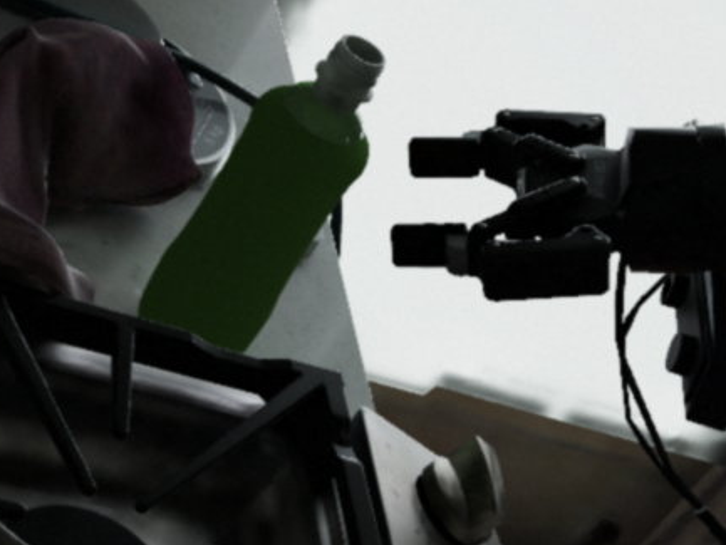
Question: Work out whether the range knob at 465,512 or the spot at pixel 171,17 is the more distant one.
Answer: The spot at pixel 171,17.

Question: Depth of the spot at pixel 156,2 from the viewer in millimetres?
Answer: Around 1178mm.

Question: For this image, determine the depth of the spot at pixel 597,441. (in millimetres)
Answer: 2108mm, roughly.

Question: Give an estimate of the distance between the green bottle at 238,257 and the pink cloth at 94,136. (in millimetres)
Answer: Around 140mm.

